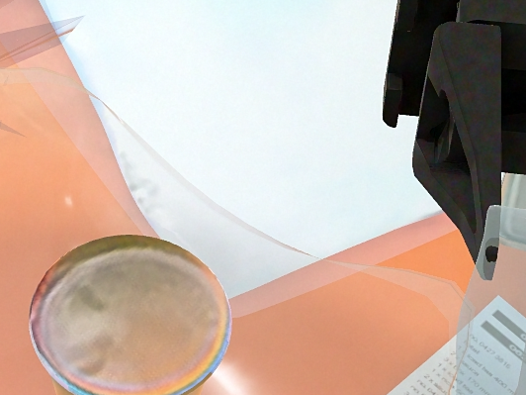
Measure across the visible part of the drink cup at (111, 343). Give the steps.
Actual size: about 8.9 cm
Edges: (30, 303), (202, 388)
Size in pixels = sqrt((202 - 30)^2 + (388 - 303)^2) = 192 px
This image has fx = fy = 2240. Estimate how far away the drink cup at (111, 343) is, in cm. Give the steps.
Distance from the camera = focal length * actual size / size in pixels = 2240 * 8.9 / 192 = 103.8 cm
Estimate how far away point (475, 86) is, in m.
0.705
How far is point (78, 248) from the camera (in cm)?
104.8
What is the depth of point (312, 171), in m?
1.180
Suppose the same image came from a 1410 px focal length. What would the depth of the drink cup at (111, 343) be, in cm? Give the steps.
Distance from the camera = focal length * actual size / size in pixels = 1410 * 8.9 / 192 = 65.4 cm
